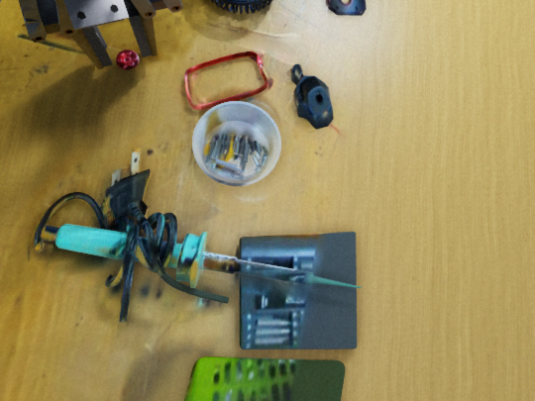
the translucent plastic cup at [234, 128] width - 6.8 cm
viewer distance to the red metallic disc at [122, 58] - 37.1 cm
